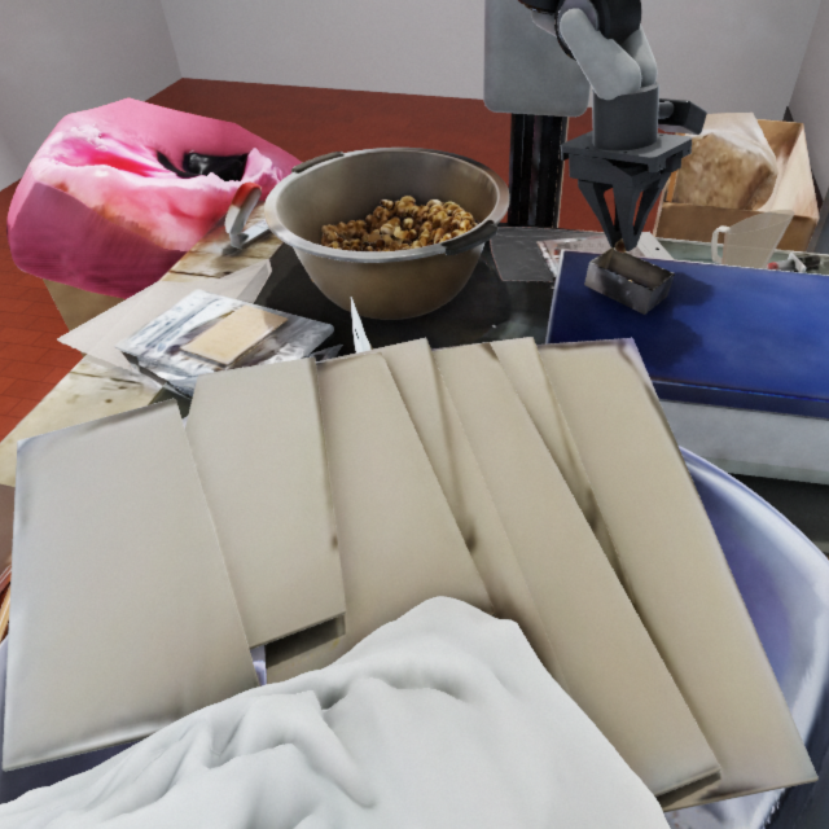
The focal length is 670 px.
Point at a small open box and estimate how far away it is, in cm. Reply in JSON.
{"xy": [600, 275], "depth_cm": 69.3}
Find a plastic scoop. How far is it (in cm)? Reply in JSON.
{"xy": [755, 232], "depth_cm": 85.0}
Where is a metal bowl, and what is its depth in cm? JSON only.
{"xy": [406, 174], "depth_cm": 95.2}
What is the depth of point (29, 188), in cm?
96.6
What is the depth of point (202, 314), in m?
0.874
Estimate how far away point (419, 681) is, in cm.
25.8
